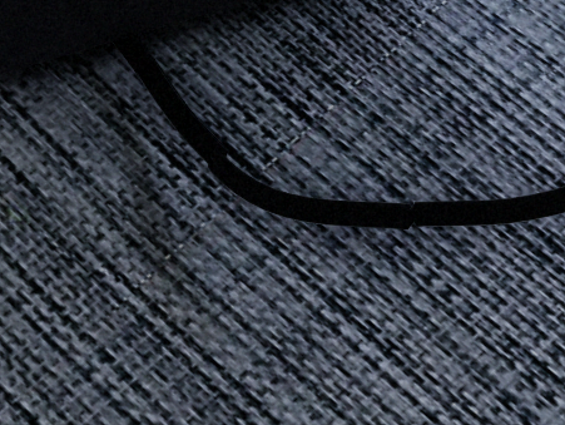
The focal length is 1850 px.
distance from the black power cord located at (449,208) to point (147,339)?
about 0.052 m
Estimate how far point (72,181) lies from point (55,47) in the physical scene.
about 0.023 m
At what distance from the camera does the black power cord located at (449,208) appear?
about 0.286 m
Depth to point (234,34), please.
about 0.326 m
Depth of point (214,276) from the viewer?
about 0.299 m
